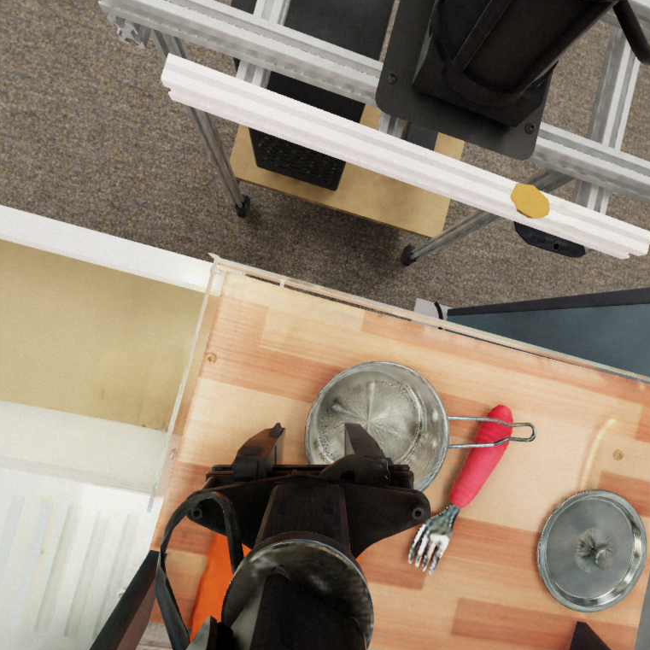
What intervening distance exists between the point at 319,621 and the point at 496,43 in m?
0.266

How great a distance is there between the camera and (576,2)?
0.462ft

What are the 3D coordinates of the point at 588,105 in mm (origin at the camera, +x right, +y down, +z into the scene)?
(738, -616, 827)

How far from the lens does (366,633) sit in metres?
0.075

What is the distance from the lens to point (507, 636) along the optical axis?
230 mm

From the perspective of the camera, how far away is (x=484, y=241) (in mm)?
792

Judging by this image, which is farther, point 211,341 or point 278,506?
point 211,341

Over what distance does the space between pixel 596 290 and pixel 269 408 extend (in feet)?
3.361

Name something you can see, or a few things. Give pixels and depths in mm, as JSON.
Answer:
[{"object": "silver lid", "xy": [604, 561], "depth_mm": 225}, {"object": "fork", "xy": [481, 467], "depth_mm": 211}]

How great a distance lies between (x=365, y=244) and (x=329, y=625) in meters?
0.748

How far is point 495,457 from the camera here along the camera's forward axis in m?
0.211

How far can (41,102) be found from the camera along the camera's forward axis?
67.2 centimetres

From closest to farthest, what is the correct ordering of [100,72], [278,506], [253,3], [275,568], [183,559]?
[275,568], [278,506], [183,559], [253,3], [100,72]

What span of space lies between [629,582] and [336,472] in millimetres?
299

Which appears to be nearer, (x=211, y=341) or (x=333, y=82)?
(x=211, y=341)

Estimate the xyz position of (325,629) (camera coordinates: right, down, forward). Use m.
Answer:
(0.000, 0.066, 0.065)

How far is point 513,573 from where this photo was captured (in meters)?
0.231

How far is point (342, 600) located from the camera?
0.075m
